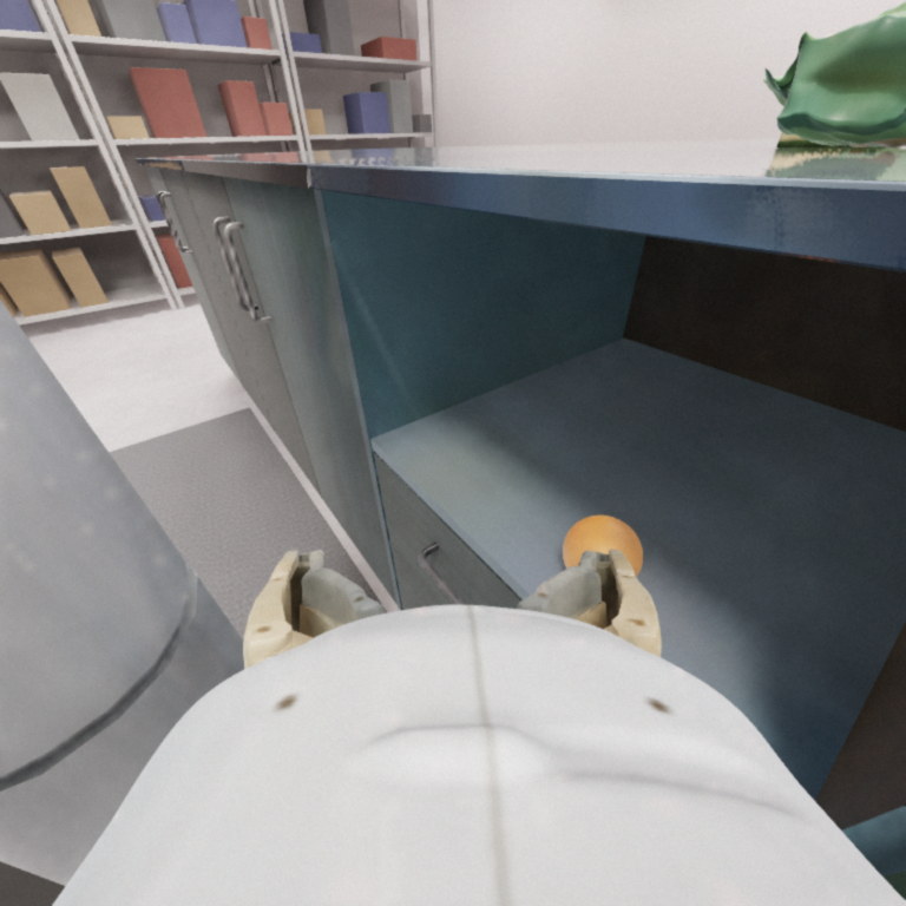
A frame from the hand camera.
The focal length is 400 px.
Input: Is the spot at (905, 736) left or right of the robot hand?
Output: Right.
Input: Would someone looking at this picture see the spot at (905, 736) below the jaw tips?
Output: Yes.
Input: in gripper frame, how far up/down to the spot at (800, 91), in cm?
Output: 25.7 cm up.
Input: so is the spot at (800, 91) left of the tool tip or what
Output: No.
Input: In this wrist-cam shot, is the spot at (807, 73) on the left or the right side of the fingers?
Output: Right.
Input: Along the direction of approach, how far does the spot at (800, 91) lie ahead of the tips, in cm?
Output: 7.3 cm.
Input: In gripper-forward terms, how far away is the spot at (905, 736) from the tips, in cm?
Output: 1.7 cm.
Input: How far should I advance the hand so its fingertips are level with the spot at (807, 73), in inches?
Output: 2.8 in.
